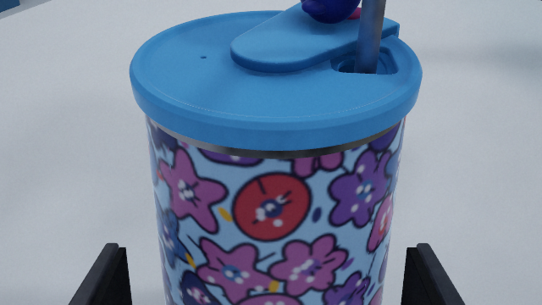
The actual distance between the surface at (157, 188) and the light blue lid at pixel (190, 69) is close to 0.034 m.
The image puts the light blue lid at pixel (190, 69) at a depth of 0.145 m.
The z-distance from the camera to the surface at (205, 158) is 0.130 m.
The camera is separated from the surface at (157, 188) by 0.153 m.
In camera coordinates, the surface at (292, 70) has a depth of 0.141 m.
Depth comparison of the surface at (244, 283) and the surface at (416, 250): the farther is the surface at (416, 250).
For the surface at (376, 268) versus the surface at (375, 98), closer to the camera is the surface at (375, 98).
